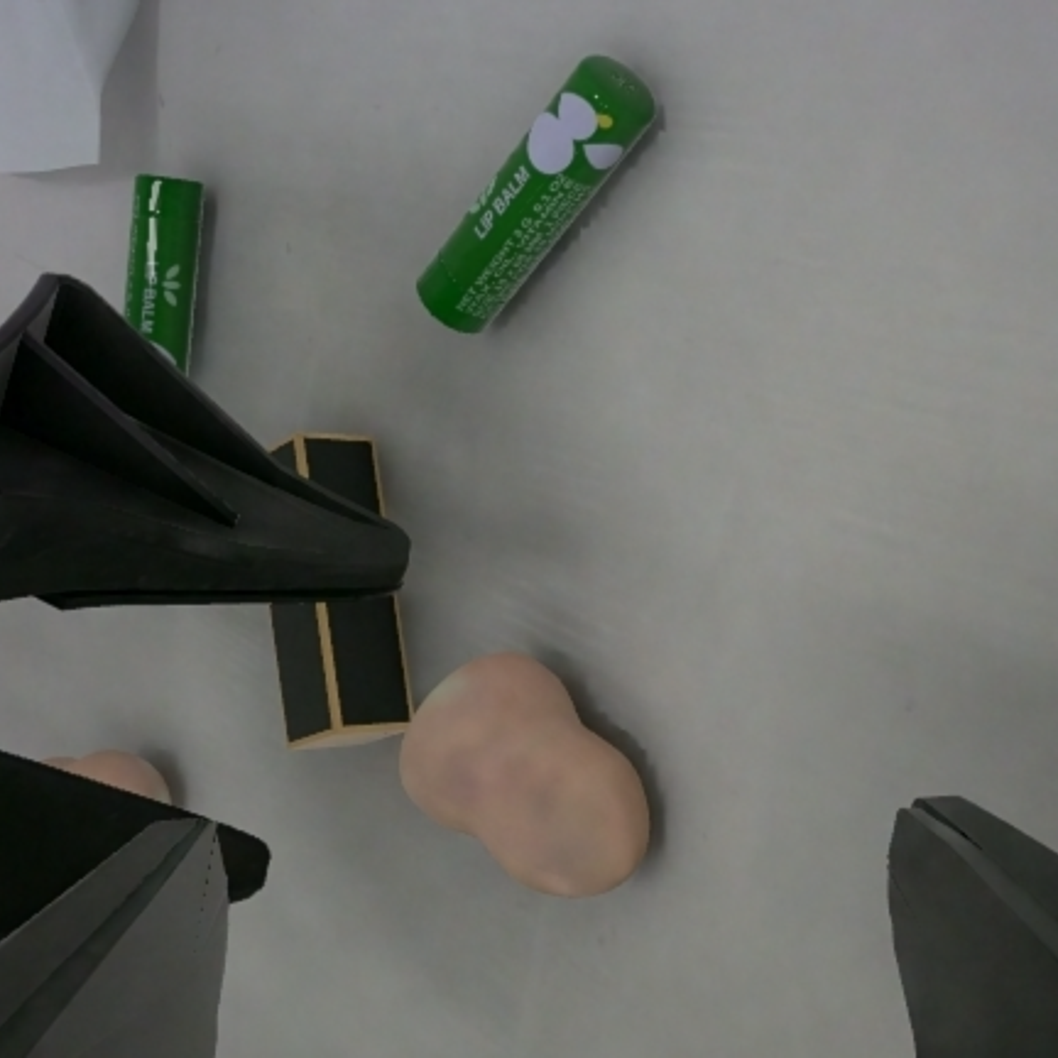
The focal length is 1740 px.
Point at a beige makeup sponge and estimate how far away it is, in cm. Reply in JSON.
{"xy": [535, 794], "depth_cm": 34.4}
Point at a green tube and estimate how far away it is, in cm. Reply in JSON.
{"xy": [461, 304], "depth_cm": 38.6}
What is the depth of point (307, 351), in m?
0.460
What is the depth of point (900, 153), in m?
0.317
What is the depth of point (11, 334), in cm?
27.9
